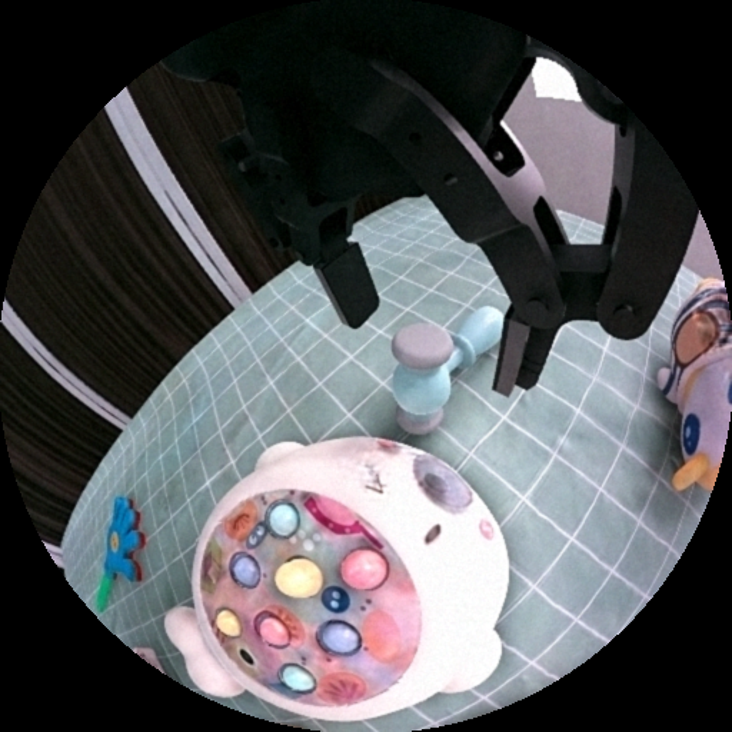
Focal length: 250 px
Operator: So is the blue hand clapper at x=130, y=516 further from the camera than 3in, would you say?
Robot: yes
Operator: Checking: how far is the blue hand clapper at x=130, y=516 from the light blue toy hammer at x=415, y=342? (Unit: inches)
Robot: 15.1
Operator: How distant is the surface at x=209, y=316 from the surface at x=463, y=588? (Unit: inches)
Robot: 28.1
